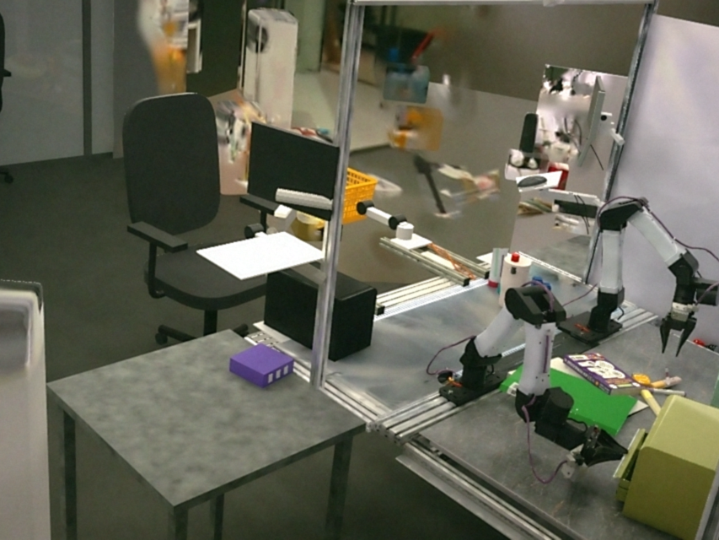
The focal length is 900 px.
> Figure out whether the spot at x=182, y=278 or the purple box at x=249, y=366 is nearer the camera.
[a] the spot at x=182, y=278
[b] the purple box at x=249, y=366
b
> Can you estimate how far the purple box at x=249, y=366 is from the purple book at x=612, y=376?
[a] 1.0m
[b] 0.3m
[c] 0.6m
a
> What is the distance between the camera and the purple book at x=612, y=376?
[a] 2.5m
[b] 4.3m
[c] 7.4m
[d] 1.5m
a
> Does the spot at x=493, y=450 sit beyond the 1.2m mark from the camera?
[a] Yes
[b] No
a
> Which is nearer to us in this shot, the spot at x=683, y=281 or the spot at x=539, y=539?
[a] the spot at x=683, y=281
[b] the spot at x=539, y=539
b
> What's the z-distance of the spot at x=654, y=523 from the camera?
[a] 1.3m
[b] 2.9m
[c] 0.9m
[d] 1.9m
d
